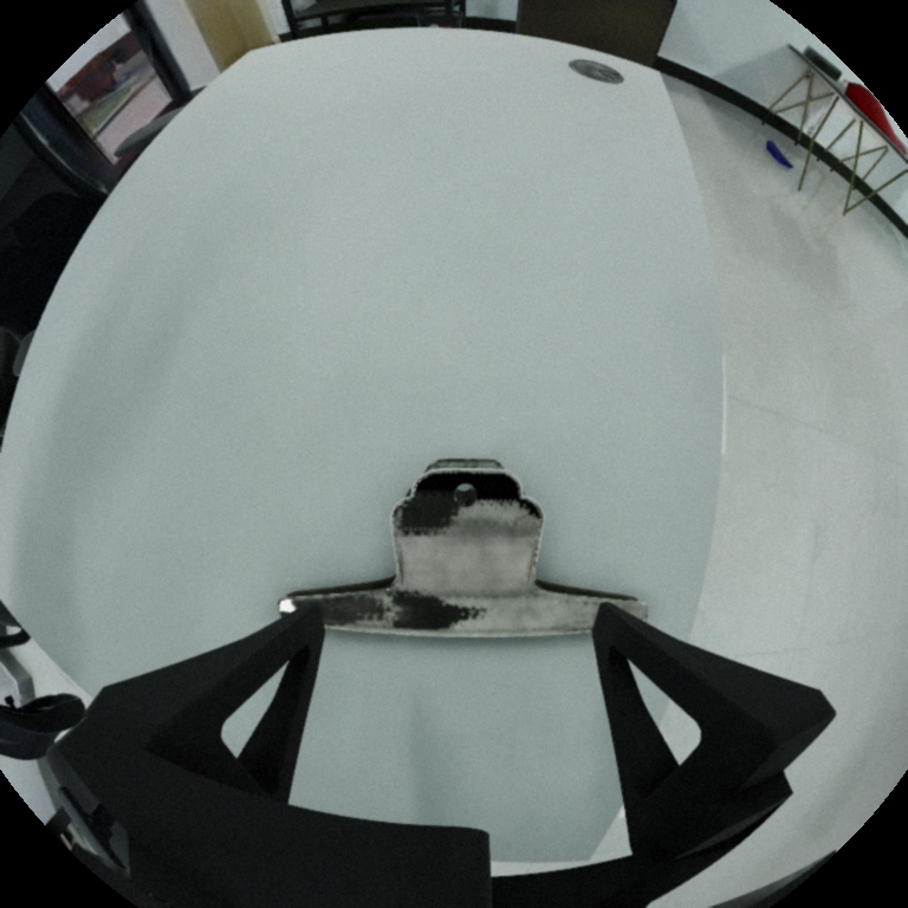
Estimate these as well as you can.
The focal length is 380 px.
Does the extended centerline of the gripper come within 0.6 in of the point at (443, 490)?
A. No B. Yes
A.
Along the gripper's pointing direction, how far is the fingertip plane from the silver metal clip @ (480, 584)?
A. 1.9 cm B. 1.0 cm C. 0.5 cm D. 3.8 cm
D.
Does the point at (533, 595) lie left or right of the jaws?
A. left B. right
B.
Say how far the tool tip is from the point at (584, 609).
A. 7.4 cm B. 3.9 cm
A.
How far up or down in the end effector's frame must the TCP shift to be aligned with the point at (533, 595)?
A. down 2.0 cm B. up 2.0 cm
A.
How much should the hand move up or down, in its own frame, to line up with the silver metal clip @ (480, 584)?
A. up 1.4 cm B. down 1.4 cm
B.
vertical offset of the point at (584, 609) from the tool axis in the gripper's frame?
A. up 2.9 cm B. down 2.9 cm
B.
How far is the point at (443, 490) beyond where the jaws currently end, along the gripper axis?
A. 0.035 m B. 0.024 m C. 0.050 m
A.
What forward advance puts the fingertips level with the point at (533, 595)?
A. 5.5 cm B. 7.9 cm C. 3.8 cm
C.
